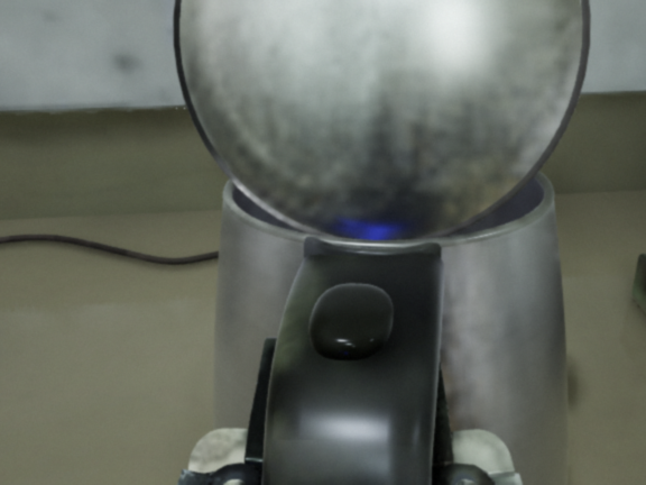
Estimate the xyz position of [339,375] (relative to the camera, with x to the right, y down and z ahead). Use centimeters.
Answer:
(0.3, 2.3, 10.8)

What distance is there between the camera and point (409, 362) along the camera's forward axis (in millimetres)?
108

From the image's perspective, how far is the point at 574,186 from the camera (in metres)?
0.639

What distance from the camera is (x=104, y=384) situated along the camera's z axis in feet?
1.307

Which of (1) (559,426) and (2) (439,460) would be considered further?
(1) (559,426)

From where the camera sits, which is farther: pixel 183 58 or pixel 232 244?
pixel 232 244

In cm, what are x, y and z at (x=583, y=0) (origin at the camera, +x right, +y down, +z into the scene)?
(5.8, -5.4, 13.4)

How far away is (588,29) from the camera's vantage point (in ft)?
0.443

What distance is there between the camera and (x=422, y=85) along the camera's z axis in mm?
141

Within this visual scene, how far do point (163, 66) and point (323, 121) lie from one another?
18.64 inches

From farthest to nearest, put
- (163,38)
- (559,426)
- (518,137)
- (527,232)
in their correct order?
(163,38) > (559,426) > (527,232) > (518,137)

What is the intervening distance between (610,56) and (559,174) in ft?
0.409

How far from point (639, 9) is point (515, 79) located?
53.5 cm

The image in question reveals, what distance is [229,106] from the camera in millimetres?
151

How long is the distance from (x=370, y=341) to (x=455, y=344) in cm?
5.6

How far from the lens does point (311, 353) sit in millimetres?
113

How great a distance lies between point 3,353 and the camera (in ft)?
1.419

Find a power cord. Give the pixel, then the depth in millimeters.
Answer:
(75, 241), 570 millimeters
